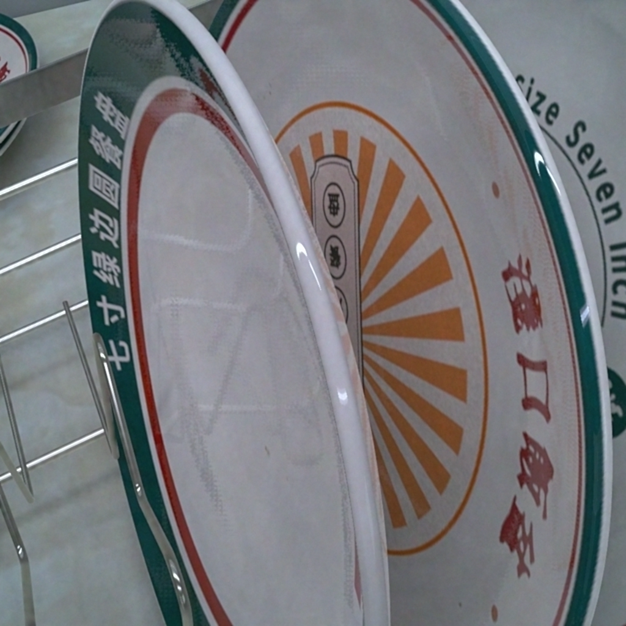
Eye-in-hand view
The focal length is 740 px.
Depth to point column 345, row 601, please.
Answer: Approximately 132 millimeters.
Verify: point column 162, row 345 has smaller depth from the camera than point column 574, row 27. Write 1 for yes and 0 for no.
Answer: 0
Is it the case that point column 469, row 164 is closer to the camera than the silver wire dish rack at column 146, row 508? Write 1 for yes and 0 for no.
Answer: 1
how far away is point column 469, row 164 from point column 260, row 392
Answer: Looks like 64 millimeters.
